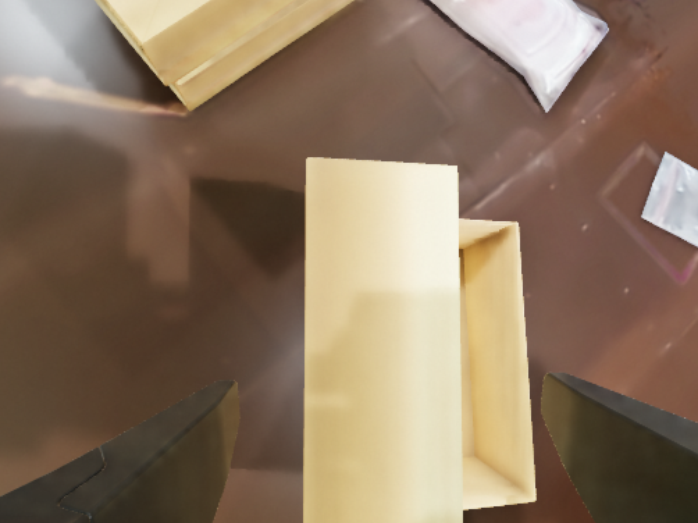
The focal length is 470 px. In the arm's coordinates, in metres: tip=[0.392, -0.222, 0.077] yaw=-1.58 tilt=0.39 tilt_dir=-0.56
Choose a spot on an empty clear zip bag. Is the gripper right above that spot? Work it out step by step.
Empty clear zip bag: pixel (691, 214)
Going straight down, the gripper lands at: (380, 391)
Offset right in the image: about 0.250 m
Offset up in the image: about 0.078 m
Image right, in the arm's axes = (cos(yaw), sin(yaw)) = (cos(-1.58), sin(-1.58)) = (-0.009, -1.000)
Image up, in the arm's axes = (-sin(yaw), cos(yaw)) = (1.000, -0.009)
Move = offset right * image right + offset up * image up = 0.250 * (-0.009, -1.000) + 0.078 * (1.000, -0.009) = (0.076, -0.251) m
Target = tip + move = (0.392, -0.222) + (0.076, -0.251) = (0.468, -0.473) m
Distance to move = sqrt(0.076^2 + (-0.251)^2) = 0.262 m
Lined up (within 0.02 m)? 0.262 >= 0.02, so no
